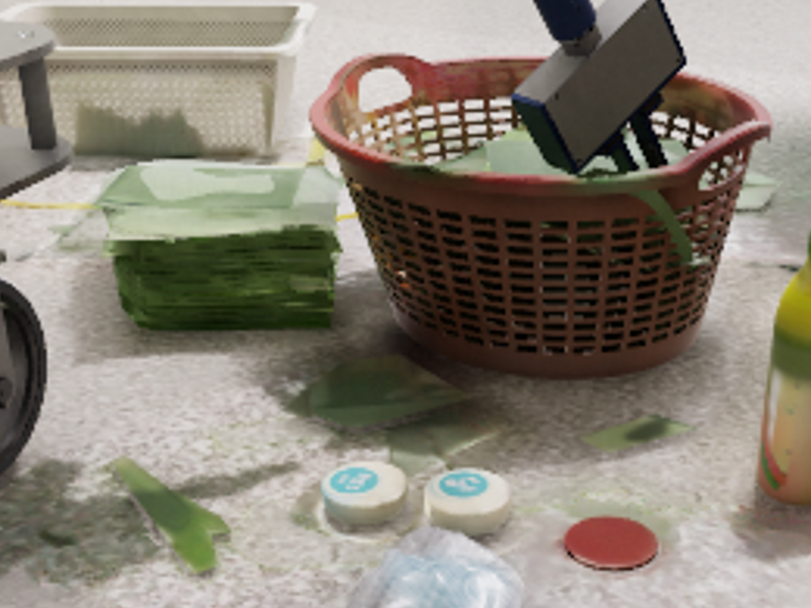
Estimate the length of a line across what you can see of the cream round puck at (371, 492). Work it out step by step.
True size ≈ 6.9 cm
Edge pixels: (322, 492), (408, 492)
Size in the image = 408 − 322 = 86 px
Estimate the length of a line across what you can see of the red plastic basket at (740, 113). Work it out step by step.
True size ≈ 36.4 cm
Edge pixels: (349, 196), (726, 238)
Size in the image = √((726 − 349)² + (238 − 196)²) = 379 px
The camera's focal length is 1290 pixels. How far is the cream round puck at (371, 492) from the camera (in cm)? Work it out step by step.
Distance from the camera = focal length × true size ÷ size in the image = 1290 × 6.9 ÷ 86 = 103.5 cm
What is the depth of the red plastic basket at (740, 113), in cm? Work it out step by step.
Distance from the camera = focal length × true size ÷ size in the image = 1290 × 36.4 ÷ 379 = 123.9 cm
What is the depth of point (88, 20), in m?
2.073
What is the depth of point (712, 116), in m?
1.377
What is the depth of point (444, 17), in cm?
277.8
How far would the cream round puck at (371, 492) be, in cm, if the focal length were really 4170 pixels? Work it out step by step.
Distance from the camera = focal length × true size ÷ size in the image = 4170 × 6.9 ÷ 86 = 334.6 cm
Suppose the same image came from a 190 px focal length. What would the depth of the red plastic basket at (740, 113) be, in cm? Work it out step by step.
Distance from the camera = focal length × true size ÷ size in the image = 190 × 36.4 ÷ 379 = 18.2 cm
